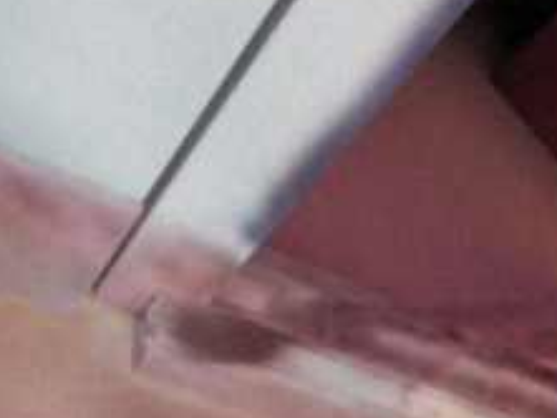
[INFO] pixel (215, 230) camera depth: 417 mm
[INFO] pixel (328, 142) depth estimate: 388 mm
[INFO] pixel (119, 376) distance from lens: 420 mm
